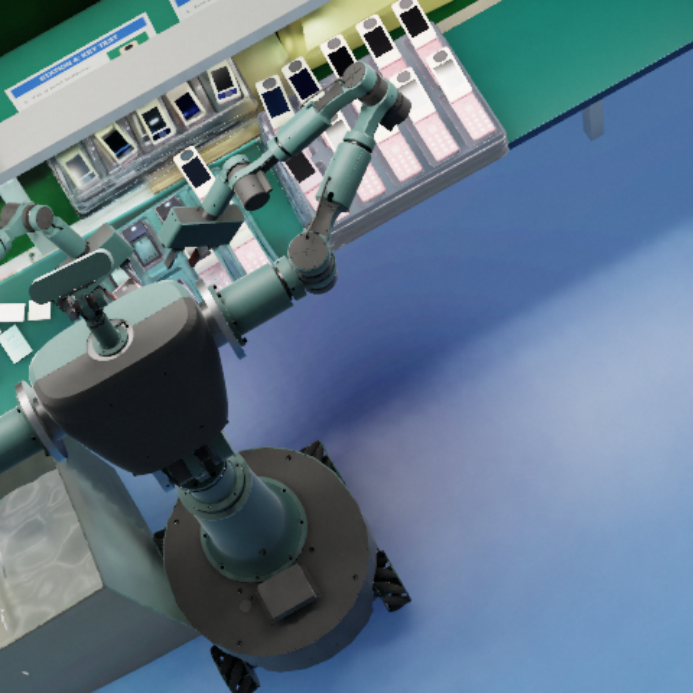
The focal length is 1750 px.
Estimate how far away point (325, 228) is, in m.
3.139
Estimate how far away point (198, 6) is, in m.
3.256
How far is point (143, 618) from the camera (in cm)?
396.3
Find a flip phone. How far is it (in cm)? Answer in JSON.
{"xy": [445, 74], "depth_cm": 361.2}
